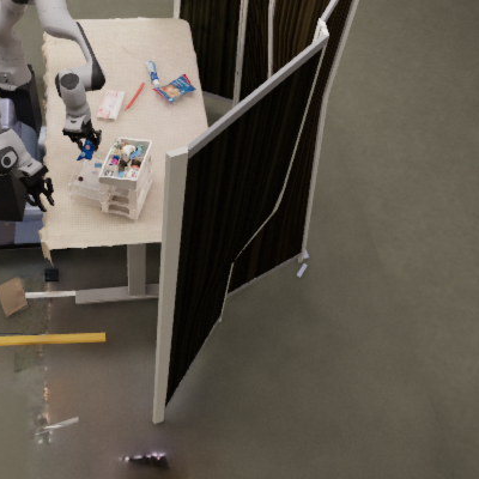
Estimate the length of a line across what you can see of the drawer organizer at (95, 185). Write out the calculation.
Real span: about 31.4 cm
Opposite edges: (77, 163), (151, 182)
Apparent span = sqrt((151 - 77)^2 + (182 - 163)^2) = 76 px
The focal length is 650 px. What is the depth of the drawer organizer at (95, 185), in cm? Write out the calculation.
Distance from the camera = focal length * real span / apparent span = 650 * 31.4 / 76 = 268.6 cm
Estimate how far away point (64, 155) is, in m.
2.760
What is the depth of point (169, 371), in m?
2.473
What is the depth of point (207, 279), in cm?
215.9
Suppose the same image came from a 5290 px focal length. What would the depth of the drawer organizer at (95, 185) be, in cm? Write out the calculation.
Distance from the camera = focal length * real span / apparent span = 5290 * 31.4 / 76 = 2185.6 cm
